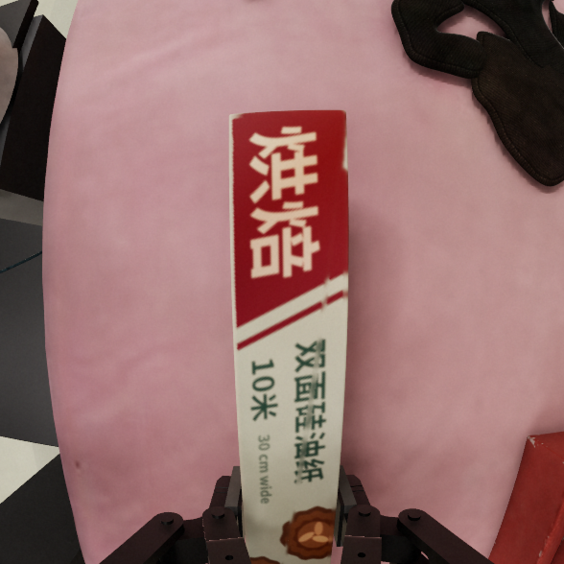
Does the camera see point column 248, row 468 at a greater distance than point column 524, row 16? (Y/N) N
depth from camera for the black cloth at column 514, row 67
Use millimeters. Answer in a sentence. It's roughly 188 millimeters from the lens.
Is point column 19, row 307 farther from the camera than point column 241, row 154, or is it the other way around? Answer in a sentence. Point column 19, row 307, it's more distant.
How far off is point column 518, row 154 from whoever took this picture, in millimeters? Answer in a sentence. It's about 192 millimeters away.
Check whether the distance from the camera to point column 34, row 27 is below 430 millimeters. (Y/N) Y
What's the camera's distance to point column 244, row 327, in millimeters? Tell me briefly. Depth: 128 millimeters.
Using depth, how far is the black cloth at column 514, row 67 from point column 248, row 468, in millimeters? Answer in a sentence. It's about 271 millimeters.
